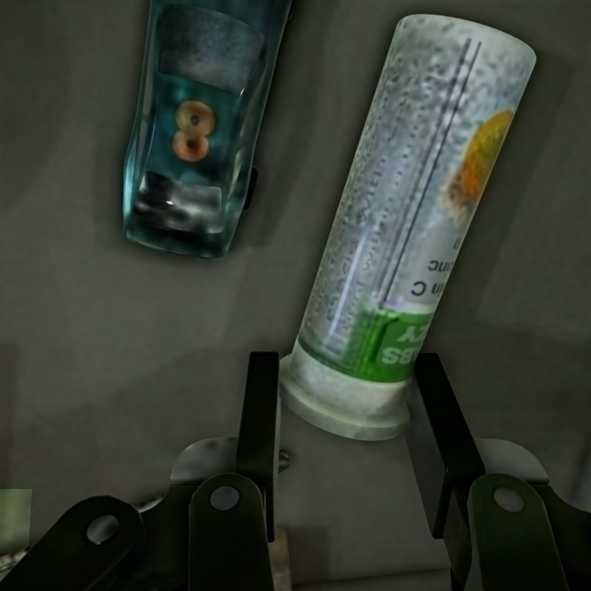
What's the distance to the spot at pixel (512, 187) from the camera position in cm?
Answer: 12.7
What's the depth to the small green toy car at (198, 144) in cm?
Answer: 9.7
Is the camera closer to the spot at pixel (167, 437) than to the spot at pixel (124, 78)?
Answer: No
